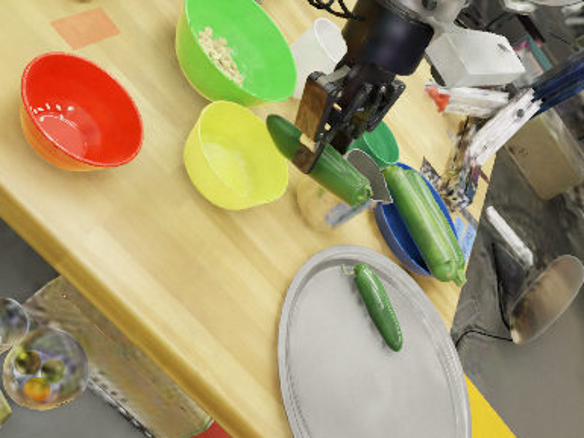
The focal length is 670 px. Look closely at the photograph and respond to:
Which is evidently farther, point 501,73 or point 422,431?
point 422,431

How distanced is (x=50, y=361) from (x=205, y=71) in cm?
63.9

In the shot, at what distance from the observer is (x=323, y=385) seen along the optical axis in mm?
694

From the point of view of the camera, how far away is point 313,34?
0.85 m

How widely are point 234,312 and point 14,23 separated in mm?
336

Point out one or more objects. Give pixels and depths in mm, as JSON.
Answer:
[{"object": "green pepper", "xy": [343, 184], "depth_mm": 634}, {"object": "light green bowl", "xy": [263, 55], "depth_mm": 830}, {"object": "yellow bowl", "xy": [228, 152], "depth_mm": 760}, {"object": "red bowl", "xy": [90, 137], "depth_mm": 623}]

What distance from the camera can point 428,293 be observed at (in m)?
0.93

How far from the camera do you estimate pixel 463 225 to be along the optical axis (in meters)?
1.10

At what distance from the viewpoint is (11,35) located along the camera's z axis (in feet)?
2.05

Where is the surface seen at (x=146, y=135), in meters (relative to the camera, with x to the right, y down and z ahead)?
(-0.146, -0.083, 0.686)

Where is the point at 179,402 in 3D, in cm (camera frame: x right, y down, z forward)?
(-19.3, 31.7, 113.9)

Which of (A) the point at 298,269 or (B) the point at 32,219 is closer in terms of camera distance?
(B) the point at 32,219

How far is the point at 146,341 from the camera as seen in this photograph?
0.59 metres

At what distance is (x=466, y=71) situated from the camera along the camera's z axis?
0.50 meters

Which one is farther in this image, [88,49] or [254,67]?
[254,67]

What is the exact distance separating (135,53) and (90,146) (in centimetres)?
15.6

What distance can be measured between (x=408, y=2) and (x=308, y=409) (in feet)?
1.29

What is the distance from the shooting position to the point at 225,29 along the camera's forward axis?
0.82 m
